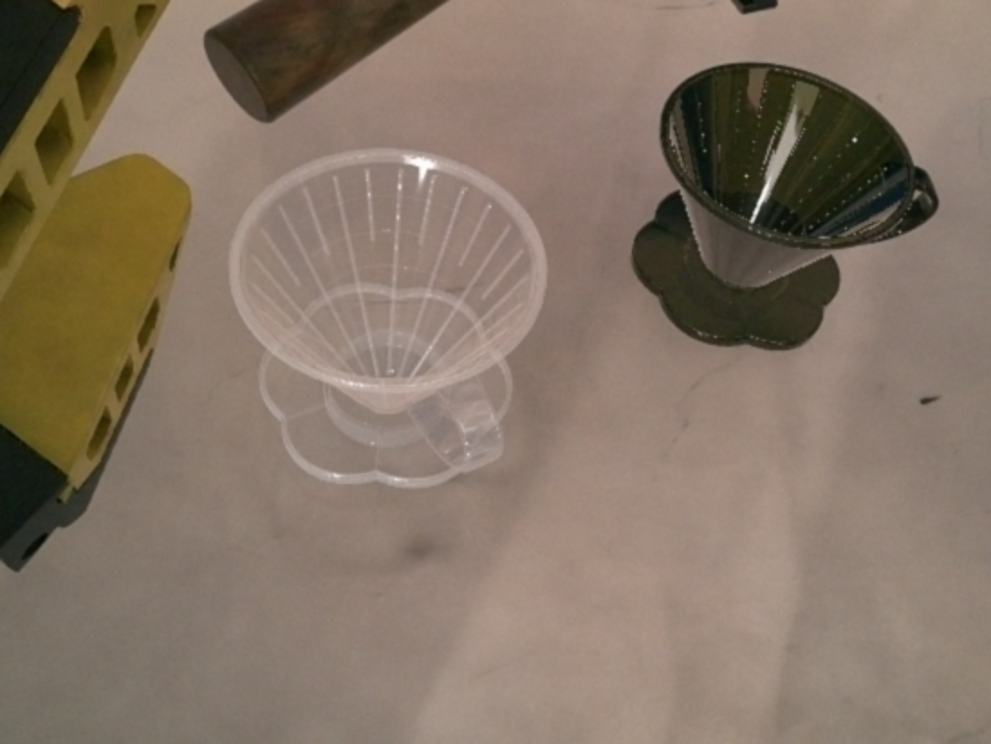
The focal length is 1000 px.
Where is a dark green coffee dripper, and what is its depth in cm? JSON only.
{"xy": [760, 161], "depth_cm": 45.6}
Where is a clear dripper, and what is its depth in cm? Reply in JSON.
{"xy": [340, 224], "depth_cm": 37.5}
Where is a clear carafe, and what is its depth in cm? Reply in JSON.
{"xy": [311, 35], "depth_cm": 20.8}
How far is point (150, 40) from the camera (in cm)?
51.9
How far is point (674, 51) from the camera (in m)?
0.579
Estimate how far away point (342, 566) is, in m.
0.361
